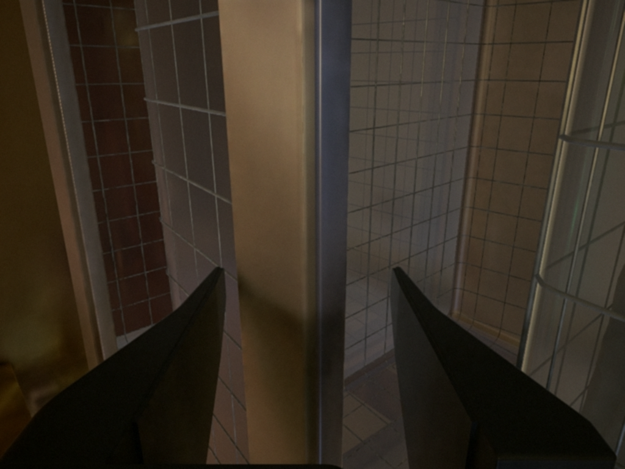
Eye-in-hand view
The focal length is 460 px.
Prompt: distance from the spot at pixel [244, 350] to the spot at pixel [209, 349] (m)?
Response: 0.029 meters.

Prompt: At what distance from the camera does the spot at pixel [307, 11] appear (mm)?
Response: 102 millimeters.

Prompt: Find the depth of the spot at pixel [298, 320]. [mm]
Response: 130 millimeters.

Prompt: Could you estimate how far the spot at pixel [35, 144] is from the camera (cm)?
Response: 66.6 centimeters.

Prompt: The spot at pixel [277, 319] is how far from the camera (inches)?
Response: 5.4 inches.

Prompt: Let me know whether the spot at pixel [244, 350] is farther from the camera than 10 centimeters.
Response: Yes.

